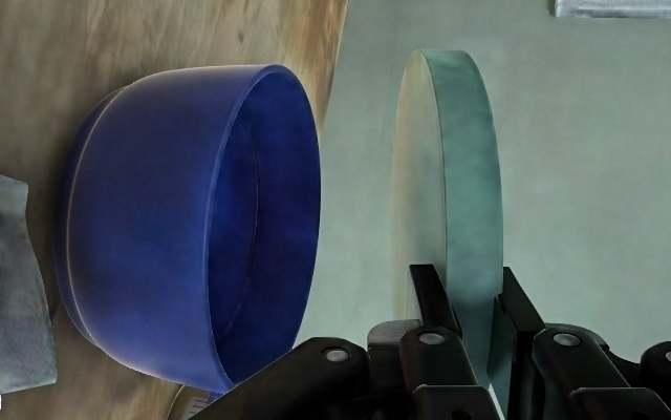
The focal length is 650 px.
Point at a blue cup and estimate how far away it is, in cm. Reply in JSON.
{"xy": [212, 277], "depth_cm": 26.5}
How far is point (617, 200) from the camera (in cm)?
40.0
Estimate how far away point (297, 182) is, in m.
0.263
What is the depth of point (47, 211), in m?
0.181
